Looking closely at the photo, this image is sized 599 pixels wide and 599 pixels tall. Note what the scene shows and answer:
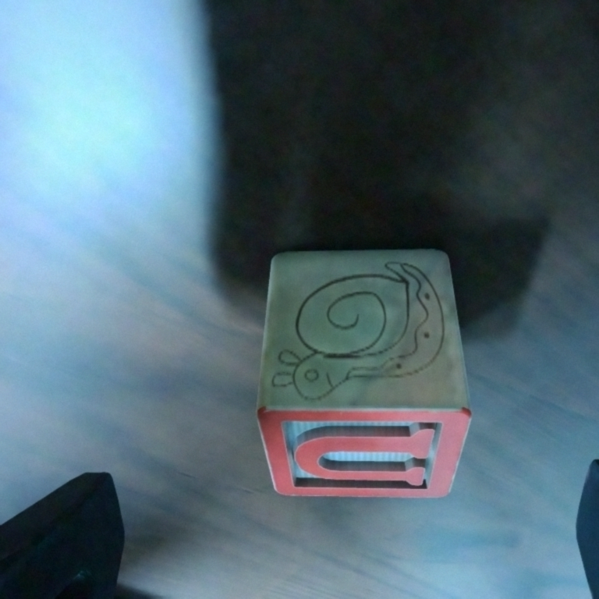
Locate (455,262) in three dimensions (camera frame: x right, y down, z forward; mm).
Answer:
(26, -6, 105)

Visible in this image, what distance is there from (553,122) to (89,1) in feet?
0.200

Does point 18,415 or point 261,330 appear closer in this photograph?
point 261,330

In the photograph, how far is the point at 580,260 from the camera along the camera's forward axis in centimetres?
10.3

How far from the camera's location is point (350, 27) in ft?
0.243

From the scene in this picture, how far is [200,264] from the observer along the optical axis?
10.8cm

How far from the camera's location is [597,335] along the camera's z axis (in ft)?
0.388

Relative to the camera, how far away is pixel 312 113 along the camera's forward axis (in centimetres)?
8.3

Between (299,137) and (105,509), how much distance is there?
62 mm

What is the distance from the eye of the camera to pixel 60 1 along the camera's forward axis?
73mm

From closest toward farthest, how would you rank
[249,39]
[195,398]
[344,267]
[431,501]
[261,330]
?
1. [249,39]
2. [344,267]
3. [261,330]
4. [195,398]
5. [431,501]

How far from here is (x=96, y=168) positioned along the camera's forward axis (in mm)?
92

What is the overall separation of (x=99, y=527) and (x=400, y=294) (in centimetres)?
5.6

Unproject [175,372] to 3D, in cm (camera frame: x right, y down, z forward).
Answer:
(-2.7, 1.6, 13.5)

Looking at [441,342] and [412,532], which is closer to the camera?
[441,342]

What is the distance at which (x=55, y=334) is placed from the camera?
126mm

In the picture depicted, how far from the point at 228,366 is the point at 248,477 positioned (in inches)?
2.28
